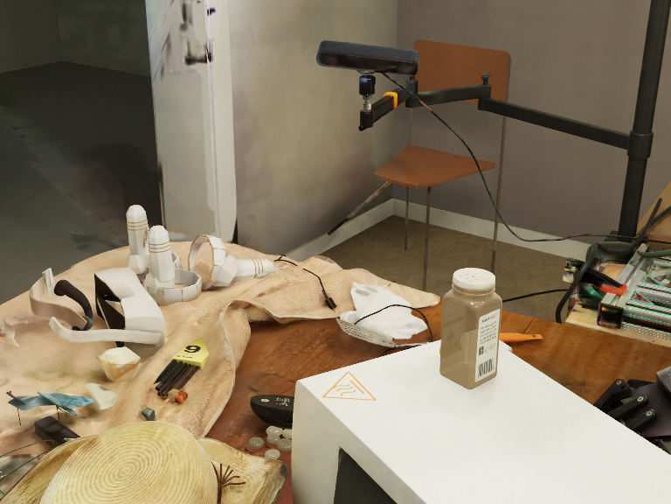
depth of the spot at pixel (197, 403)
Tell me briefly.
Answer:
116.1 cm.
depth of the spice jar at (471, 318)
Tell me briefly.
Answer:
81.0 cm.
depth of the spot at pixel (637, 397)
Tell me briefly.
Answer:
86.3 cm.
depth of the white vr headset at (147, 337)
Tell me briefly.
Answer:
124.6 cm.
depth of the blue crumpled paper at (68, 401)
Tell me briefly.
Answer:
111.6 cm.
